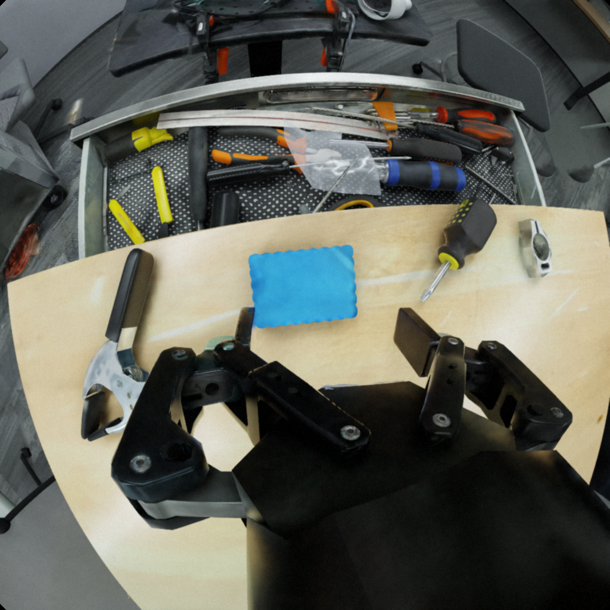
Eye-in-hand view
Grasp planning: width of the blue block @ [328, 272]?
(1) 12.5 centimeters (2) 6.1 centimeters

2

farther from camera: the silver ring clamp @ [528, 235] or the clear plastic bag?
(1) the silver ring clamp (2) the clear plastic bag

2

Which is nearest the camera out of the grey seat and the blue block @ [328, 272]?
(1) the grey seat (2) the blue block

2

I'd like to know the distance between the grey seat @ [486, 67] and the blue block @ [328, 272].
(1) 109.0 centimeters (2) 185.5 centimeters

1

